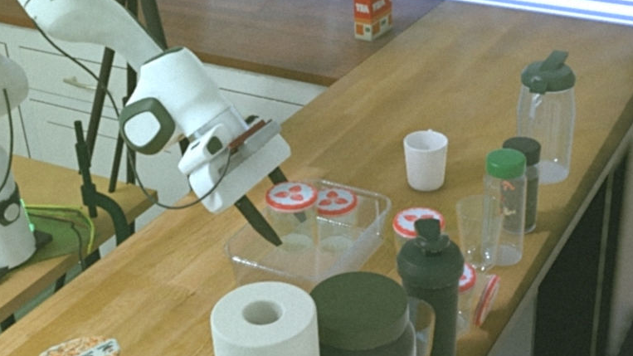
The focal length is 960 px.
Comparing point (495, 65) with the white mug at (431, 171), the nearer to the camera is the white mug at (431, 171).
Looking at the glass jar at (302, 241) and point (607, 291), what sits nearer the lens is the glass jar at (302, 241).
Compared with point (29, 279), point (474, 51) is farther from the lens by forty-eight centimetres.
